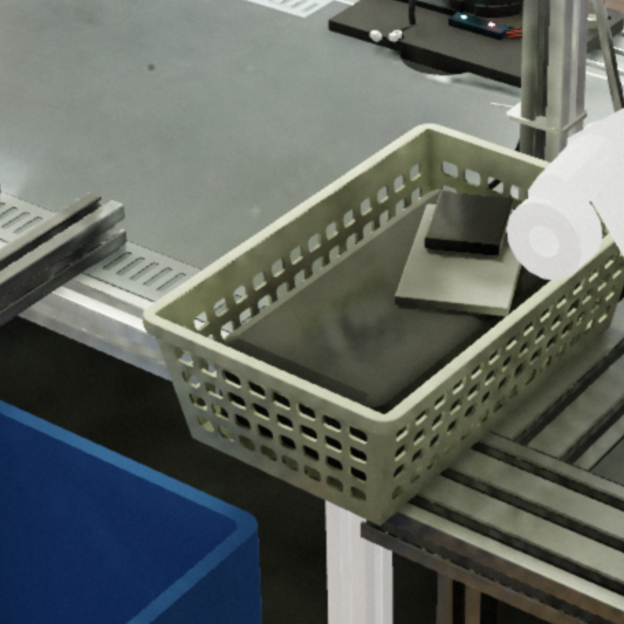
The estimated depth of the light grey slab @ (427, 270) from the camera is one hundred twenty-two centimetres.
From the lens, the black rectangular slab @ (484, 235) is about one hundred twenty-four centimetres away.
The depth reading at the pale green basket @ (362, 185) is one hundred twenty-nine centimetres.
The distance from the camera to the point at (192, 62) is one hundred sixty-one centimetres.
